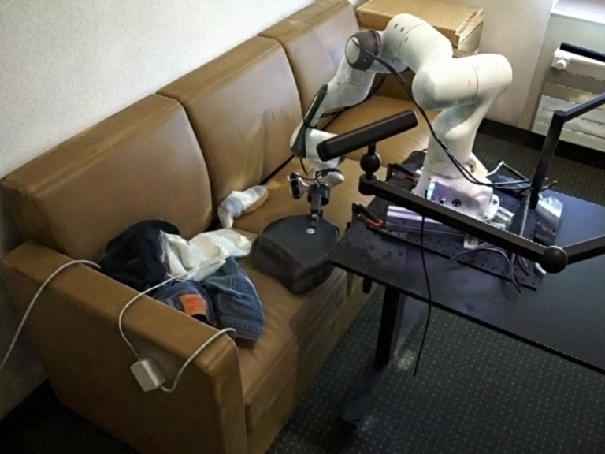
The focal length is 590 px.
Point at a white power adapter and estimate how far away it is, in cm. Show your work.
Position in the image: (144, 377)
Edge pixels: (138, 358), (156, 388)
Apparent span = sqrt((156 - 138)^2 + (388 - 358)^2) = 35 px
Real span: about 8.4 cm
Depth = focal length * real span / apparent span = 590 * 8.4 / 35 = 141.6 cm
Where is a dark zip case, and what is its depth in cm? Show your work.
Position in the image: (293, 249)
Edge pixels: (268, 224), (331, 273)
Apparent span = sqrt((331 - 268)^2 + (273 - 224)^2) = 80 px
Real span: about 25.1 cm
Depth = focal length * real span / apparent span = 590 * 25.1 / 80 = 185.1 cm
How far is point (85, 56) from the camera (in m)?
1.637
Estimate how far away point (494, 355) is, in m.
2.217
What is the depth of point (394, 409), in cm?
202.5
